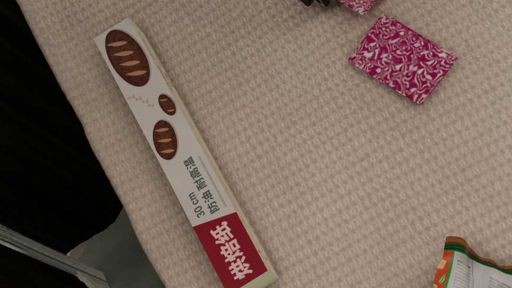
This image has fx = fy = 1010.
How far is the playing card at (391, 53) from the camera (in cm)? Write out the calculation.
Actual size ≈ 8.6 cm
Edge pixels: (364, 37), (438, 81)
Apparent size = √((438 − 364)² + (81 − 37)²) = 86 px
Depth = focal length × actual size ÷ apparent size = 1010 × 8.6 ÷ 86 = 101.0 cm
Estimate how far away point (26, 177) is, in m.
1.423
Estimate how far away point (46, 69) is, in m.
1.371
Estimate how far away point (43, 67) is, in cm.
136.3
